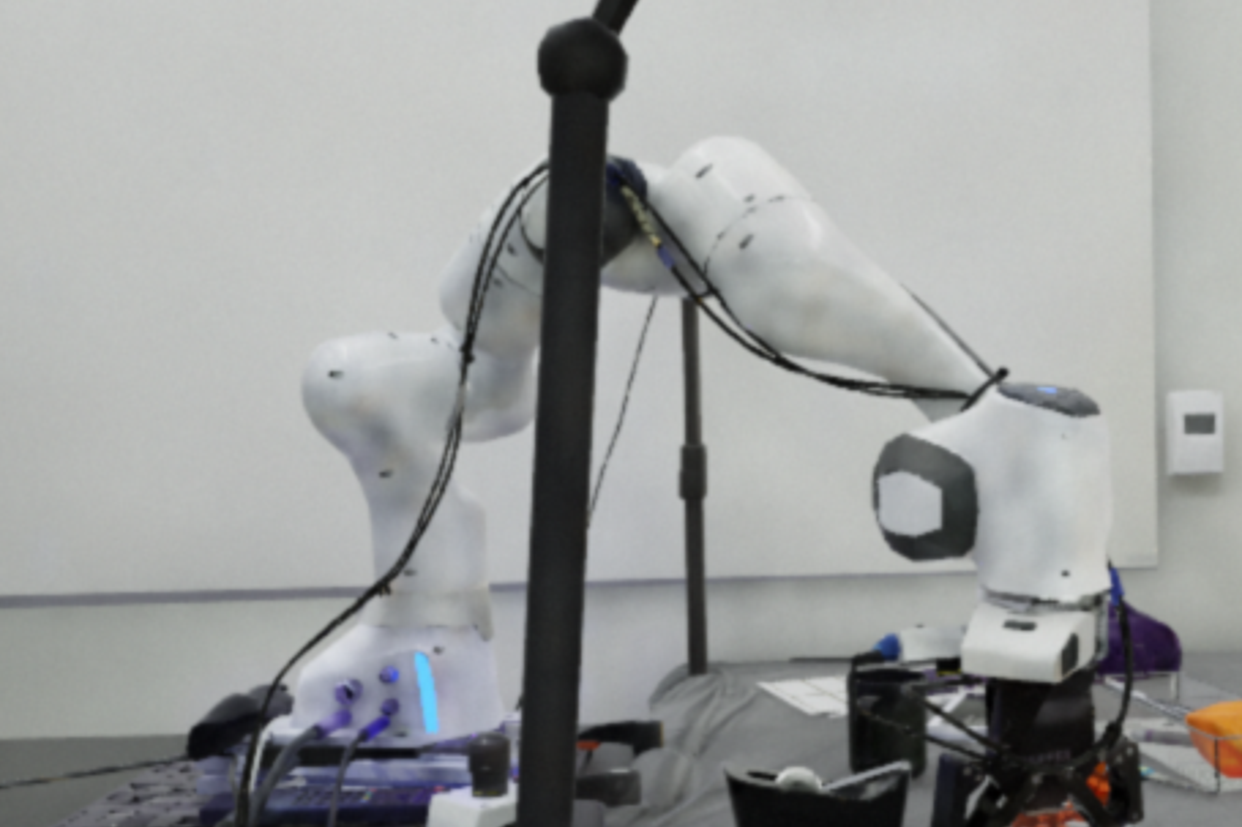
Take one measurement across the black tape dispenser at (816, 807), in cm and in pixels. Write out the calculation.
Real size ≈ 14.8 cm
Endpoints: (732, 810), (906, 804)
Size in pixels = √((906 − 732)² + (810 − 804)²) = 174 px
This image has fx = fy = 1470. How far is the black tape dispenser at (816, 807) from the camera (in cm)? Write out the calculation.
Distance from the camera = focal length × real size / size in pixels = 1470 × 14.8 / 174 = 125.0 cm
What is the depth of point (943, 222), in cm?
217.7
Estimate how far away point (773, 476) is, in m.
2.19
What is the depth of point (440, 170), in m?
2.17
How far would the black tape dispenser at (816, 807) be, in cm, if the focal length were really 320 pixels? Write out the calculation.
Distance from the camera = focal length × real size / size in pixels = 320 × 14.8 / 174 = 27.2 cm
